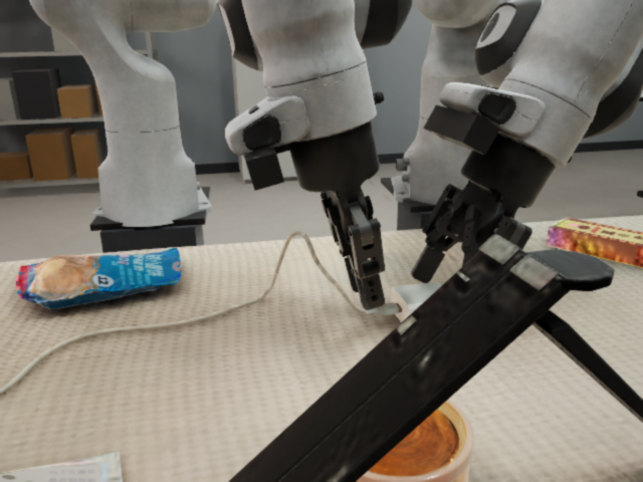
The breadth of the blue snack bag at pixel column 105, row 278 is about 55 millimetres.
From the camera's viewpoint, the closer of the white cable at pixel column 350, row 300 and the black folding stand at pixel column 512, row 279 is the black folding stand.
